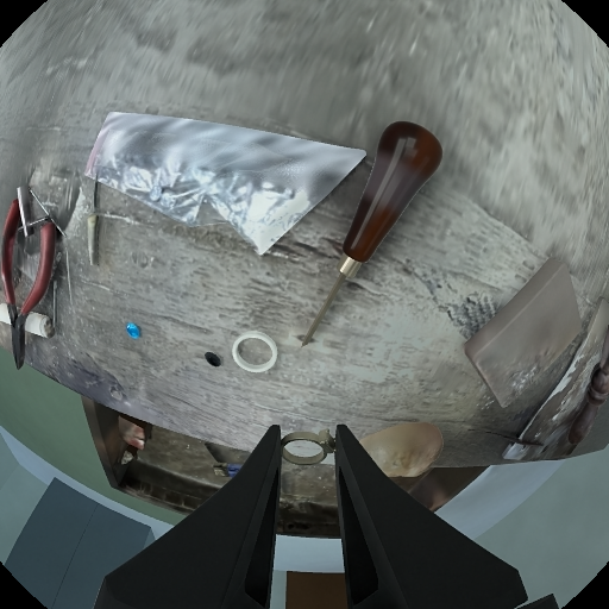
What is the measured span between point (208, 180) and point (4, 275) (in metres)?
0.150

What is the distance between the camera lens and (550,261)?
0.107 meters

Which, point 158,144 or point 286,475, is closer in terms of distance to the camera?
point 158,144

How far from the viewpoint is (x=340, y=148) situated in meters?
0.094

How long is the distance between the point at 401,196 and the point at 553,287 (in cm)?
10.3

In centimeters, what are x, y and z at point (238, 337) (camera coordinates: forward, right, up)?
(12.3, -3.0, -1.5)

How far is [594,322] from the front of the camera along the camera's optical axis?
120 mm

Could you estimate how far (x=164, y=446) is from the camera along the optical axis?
30.0cm

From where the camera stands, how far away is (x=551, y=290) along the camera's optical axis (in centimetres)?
10.3

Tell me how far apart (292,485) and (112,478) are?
0.259m

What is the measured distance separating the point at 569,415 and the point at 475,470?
6.27 inches

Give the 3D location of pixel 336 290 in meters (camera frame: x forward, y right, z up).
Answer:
(0.111, 0.013, 0.006)

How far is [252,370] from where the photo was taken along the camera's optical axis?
12.7cm

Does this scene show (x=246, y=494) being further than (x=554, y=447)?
No

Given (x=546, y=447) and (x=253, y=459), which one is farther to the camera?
(x=546, y=447)

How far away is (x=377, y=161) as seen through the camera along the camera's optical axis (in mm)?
86

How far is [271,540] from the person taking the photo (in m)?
0.061

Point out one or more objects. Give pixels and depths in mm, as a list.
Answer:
- red handled pliers (19,327): 104 mm
- crumpled plastic bag (237,167): 95 mm
- square block (551,297): 105 mm
- ring (326,443): 84 mm
